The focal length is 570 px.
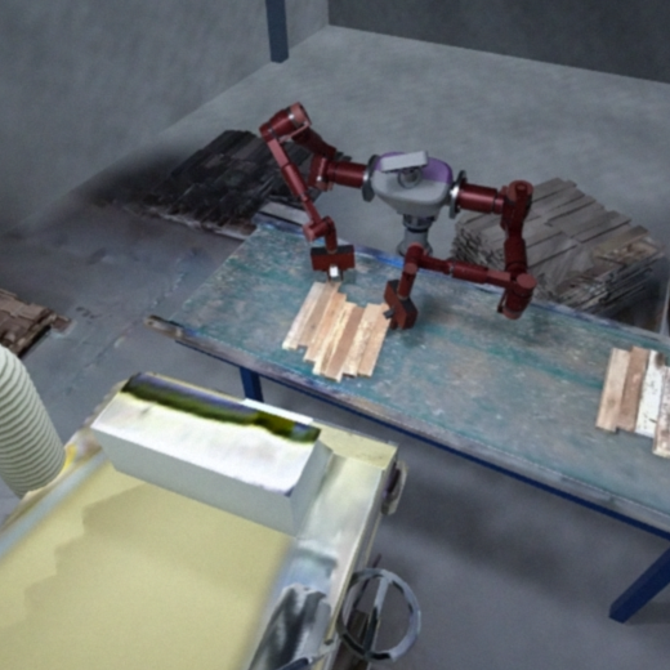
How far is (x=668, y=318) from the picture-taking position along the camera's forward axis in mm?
3111

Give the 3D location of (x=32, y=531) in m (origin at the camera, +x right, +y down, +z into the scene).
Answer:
(-0.665, 0.432, 1.217)

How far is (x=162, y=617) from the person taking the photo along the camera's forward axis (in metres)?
1.094

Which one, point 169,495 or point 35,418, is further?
point 169,495

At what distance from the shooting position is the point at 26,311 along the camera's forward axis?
3.029 m

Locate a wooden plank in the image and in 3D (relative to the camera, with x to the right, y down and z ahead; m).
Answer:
[655,389], at (1.047, 0.180, 1.888)

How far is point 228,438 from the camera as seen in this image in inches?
45.98

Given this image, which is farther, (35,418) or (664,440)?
(664,440)

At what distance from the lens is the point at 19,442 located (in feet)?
3.698

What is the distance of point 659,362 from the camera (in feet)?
6.454

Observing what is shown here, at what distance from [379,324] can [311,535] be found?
104.5cm

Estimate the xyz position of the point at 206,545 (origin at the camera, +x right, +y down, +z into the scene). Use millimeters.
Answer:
(-274, 450, 1194)

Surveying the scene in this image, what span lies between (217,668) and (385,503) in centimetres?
56.7

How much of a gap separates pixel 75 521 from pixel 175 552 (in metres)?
0.248

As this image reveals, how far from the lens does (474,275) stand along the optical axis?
5.936 feet

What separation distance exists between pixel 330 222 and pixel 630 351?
1.137 meters

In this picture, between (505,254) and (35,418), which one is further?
(505,254)

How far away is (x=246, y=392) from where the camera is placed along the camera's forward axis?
89.34 inches
